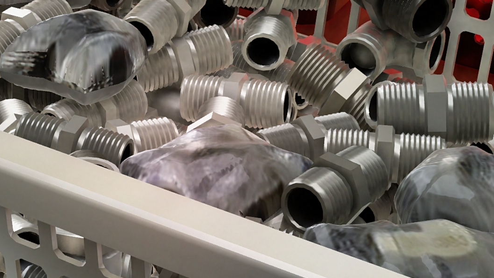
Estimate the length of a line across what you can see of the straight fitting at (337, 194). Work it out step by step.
Real size ≈ 2.3 cm
Edges: (312, 164), (356, 217)
Size in pixels = sqrt((356 - 312)^2 + (217 - 164)^2) = 69 px
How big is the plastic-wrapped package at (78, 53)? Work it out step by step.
Real size ≈ 4.9 cm
Edges: (17, 36), (138, 71)
Size in pixels = sqrt((138 - 17)^2 + (71 - 36)^2) = 126 px
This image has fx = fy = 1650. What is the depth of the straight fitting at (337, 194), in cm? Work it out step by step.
Depth = focal length * real size / size in pixels = 1650 * 2.3 / 69 = 55.0 cm
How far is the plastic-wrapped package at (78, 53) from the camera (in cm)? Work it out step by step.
Depth = focal length * real size / size in pixels = 1650 * 4.9 / 126 = 64.2 cm
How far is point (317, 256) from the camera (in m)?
0.42
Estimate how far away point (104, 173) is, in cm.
45.4
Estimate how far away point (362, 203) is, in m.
0.55
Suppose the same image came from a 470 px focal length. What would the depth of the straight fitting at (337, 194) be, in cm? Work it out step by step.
Depth = focal length * real size / size in pixels = 470 * 2.3 / 69 = 15.7 cm
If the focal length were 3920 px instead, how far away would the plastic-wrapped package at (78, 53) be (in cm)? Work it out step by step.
Depth = focal length * real size / size in pixels = 3920 * 4.9 / 126 = 152.4 cm
